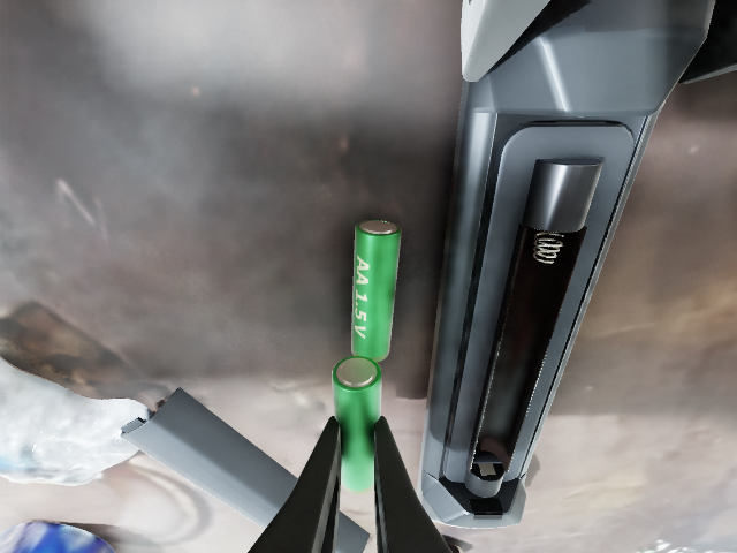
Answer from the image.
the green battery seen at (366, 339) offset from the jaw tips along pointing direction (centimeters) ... 2
